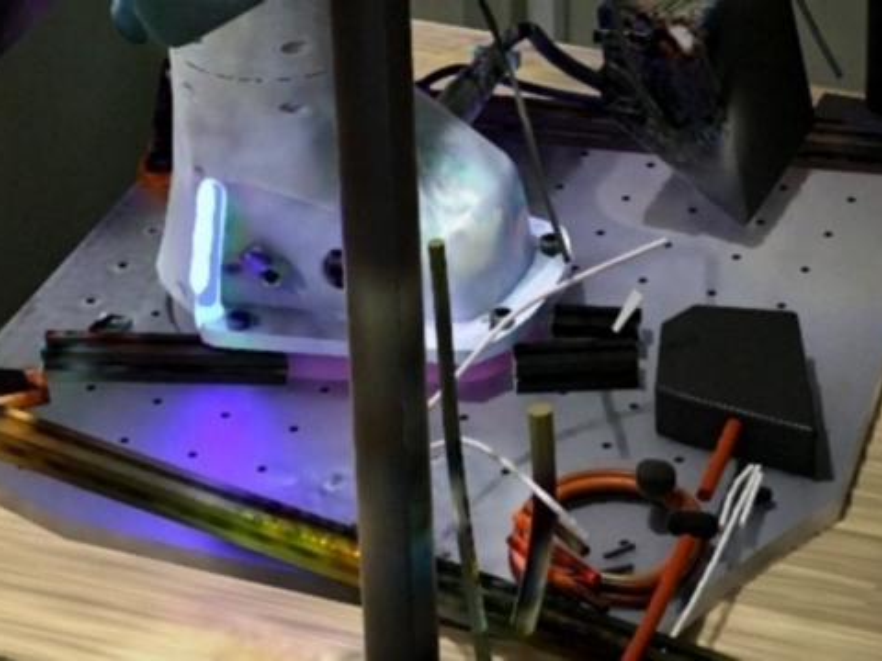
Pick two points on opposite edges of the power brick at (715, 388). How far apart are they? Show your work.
Real size ≈ 8.1 cm
Endpoints: (654, 384), (812, 395)
Apparent size = √((812 - 654)² + (395 - 384)²) = 158 px
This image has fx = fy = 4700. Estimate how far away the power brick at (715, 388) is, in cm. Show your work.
Depth = focal length × real size / apparent size = 4700 × 8.1 / 158 = 240.9 cm
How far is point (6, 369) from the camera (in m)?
2.478
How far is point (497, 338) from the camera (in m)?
2.450
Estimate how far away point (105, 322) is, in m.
2.515
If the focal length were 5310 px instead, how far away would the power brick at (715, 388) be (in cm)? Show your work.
Depth = focal length × real size / apparent size = 5310 × 8.1 / 158 = 272.2 cm
